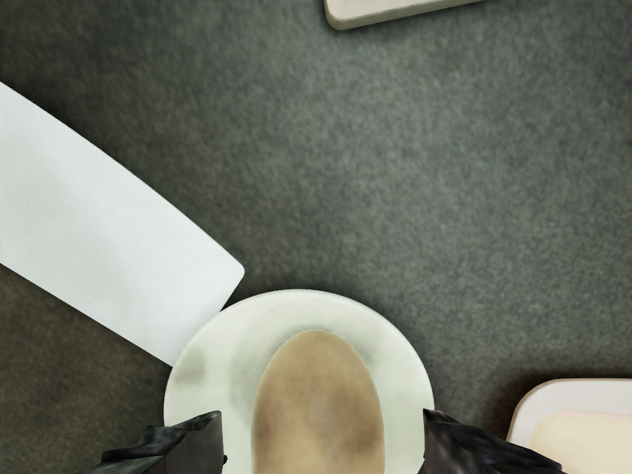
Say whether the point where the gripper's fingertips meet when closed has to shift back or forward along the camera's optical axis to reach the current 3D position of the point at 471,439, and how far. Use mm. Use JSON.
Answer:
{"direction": "back", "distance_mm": 22}

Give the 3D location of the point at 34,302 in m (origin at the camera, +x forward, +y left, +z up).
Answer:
(0.117, 0.108, -0.025)

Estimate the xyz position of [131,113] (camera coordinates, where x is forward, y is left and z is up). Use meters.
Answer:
(0.107, 0.065, 0.043)

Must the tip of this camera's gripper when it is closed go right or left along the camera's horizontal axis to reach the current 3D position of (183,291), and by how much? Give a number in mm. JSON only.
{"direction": "left", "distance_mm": 51}

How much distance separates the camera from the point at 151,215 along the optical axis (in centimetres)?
10.8

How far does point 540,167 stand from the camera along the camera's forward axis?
0.358ft

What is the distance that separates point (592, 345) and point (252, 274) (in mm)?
135

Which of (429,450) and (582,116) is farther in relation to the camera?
(582,116)

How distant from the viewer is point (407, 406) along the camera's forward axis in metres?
0.11

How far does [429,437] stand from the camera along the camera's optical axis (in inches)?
3.18

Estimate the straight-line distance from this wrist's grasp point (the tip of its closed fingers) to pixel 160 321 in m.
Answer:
0.07

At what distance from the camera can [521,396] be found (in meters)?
0.12

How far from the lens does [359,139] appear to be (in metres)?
0.11

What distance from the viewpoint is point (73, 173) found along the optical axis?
0.10 meters

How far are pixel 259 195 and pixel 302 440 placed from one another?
7.7 cm

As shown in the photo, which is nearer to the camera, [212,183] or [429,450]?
[429,450]

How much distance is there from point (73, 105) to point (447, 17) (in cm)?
13.2

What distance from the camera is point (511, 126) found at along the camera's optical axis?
0.11 meters

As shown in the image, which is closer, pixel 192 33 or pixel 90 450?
pixel 192 33

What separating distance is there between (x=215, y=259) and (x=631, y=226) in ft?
0.50

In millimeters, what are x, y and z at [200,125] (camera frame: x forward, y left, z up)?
(107, 41, 39)

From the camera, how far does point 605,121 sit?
0.351 feet

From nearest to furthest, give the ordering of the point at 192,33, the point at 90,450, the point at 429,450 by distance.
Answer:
the point at 429,450, the point at 192,33, the point at 90,450

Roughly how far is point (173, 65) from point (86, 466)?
16.4 centimetres

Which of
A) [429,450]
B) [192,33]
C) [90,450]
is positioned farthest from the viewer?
[90,450]

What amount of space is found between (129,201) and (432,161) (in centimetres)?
10.8

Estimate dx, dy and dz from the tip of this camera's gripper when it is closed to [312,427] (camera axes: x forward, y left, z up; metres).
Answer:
(-0.012, 0.003, 0.010)
